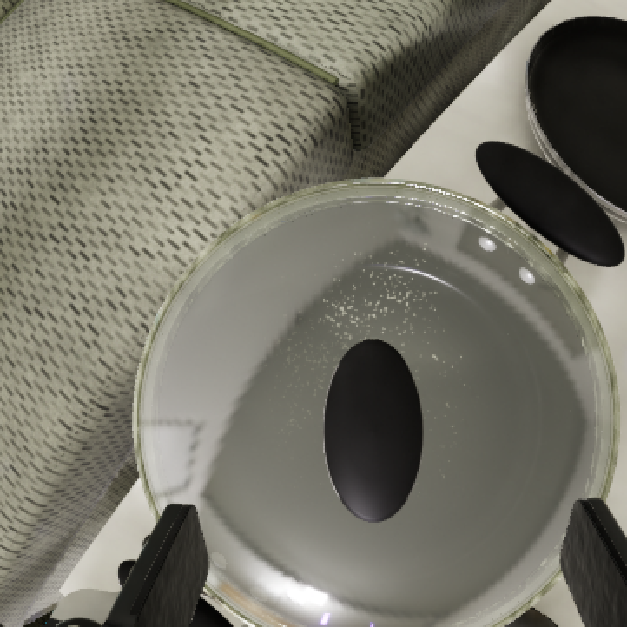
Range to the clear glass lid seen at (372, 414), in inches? 6.1
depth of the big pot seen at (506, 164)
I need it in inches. 9.0
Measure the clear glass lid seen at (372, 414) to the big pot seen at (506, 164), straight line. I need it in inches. 6.0
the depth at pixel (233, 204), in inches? 15.7
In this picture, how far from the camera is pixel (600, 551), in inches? 3.0
